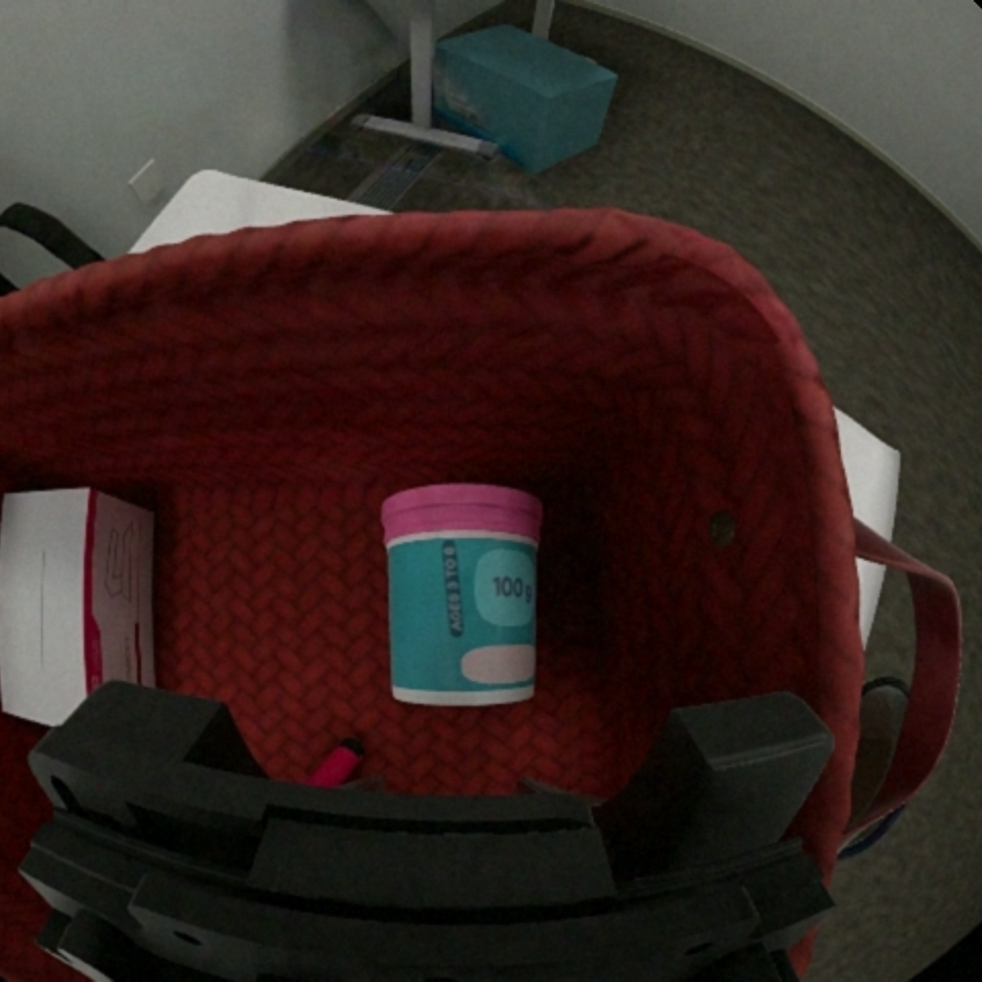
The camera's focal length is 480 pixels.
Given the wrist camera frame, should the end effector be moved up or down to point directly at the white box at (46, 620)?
It's up.
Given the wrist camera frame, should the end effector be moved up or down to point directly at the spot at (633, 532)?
It's up.
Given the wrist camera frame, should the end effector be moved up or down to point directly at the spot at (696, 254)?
It's up.
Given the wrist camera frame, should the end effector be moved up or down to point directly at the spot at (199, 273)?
It's up.
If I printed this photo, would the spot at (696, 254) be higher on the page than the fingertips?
Yes.
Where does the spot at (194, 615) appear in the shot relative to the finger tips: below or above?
The spot at (194, 615) appears above the finger tips in the shot.
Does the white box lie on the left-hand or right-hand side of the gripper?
It's left for the white box.
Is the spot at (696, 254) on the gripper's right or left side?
From what I can see, right.
